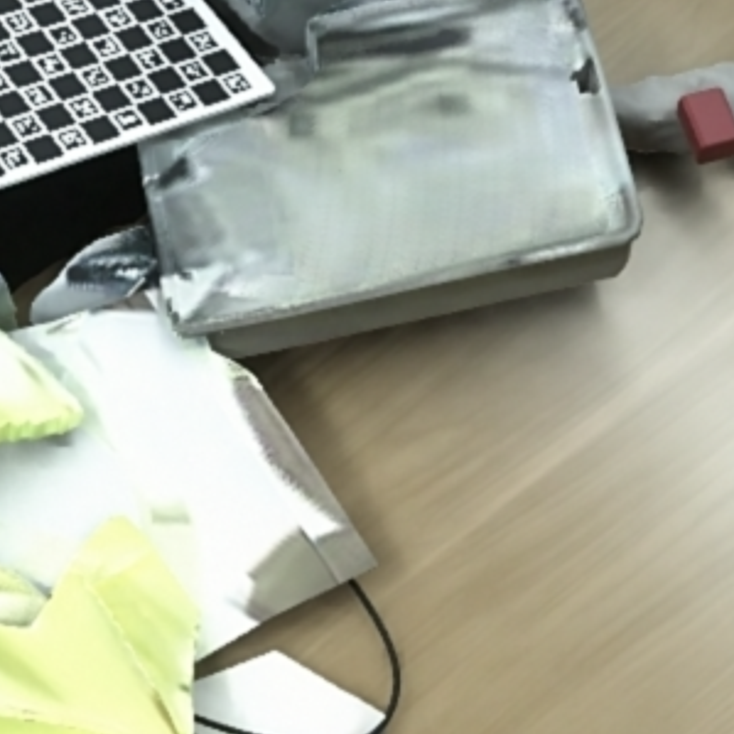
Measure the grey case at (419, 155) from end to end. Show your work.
Physical size ≈ 30.0 cm
Edge pixels: (150, 214), (615, 113)
Size in the image = √((615 − 150)² + (214 − 113)²) = 476 px
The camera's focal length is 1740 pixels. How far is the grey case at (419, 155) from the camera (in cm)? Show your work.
Depth = focal length × physical size ÷ size in the image = 1740 × 30.0 ÷ 476 = 109.7 cm
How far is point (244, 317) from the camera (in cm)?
107.3
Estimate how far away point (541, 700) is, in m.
1.030
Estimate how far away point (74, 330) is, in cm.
110.4
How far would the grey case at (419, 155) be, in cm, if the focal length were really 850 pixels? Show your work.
Depth = focal length × physical size ÷ size in the image = 850 × 30.0 ÷ 476 = 53.6 cm
